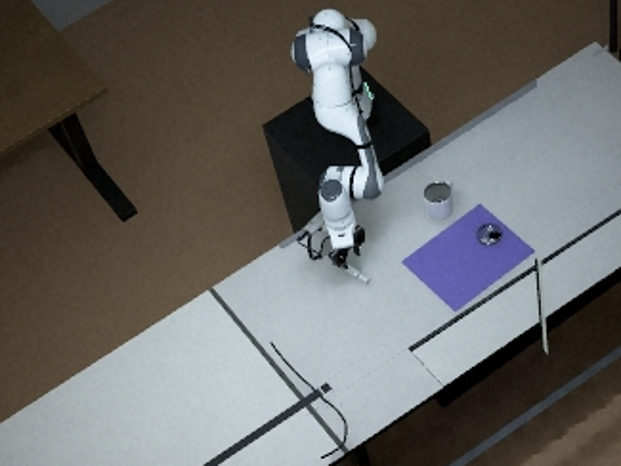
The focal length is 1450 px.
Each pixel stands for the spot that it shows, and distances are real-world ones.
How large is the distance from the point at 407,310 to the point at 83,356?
4.869ft

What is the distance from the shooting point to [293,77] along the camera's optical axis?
19.717 ft

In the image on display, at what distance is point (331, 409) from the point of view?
424.7cm

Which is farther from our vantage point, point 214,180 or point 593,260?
point 214,180

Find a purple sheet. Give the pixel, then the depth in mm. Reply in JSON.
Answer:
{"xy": [436, 266], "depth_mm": 4484}

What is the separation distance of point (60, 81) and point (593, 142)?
1888 mm

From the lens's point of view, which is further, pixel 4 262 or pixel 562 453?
pixel 4 262

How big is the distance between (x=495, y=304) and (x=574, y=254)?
11.64 inches

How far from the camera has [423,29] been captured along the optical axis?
6050 millimetres

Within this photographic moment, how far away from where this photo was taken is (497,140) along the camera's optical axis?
4.75 metres

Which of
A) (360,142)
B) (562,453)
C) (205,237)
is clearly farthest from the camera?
(205,237)

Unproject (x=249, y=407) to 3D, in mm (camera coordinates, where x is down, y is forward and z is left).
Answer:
(516, 4298, 180)

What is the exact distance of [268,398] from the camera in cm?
430.7

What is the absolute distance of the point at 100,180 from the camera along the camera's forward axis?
5.80 metres

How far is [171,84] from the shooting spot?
20.011 feet

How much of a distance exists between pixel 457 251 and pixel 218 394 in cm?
86.0

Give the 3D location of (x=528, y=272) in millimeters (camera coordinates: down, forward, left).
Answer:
(120, 4437, -668)

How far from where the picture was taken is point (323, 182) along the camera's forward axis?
4.21 metres

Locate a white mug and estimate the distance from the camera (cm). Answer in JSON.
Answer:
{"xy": [436, 203], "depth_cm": 451.4}
